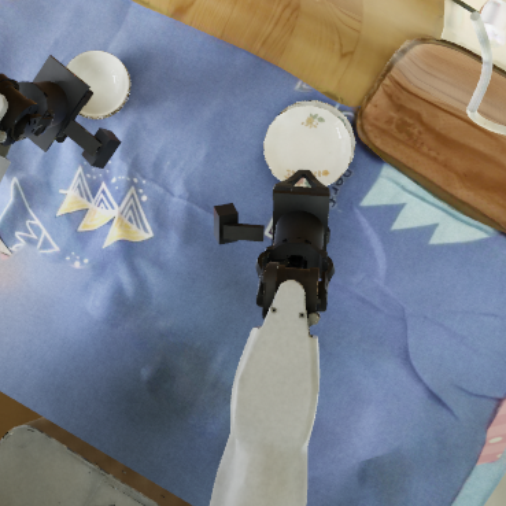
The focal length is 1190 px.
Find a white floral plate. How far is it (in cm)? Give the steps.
Location: (283, 146)
Endpoints: (264, 139), (352, 150)
Span in the image = sqrt((352 - 264)**2 + (150 - 139)**2) = 89 px
Actual span ~ 11.4 cm
Depth = focal length * actual span / span in the image = 1190 * 11.4 / 89 = 152.4 cm
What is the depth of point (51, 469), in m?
2.06
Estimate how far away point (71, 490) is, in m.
2.06
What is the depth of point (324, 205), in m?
1.39
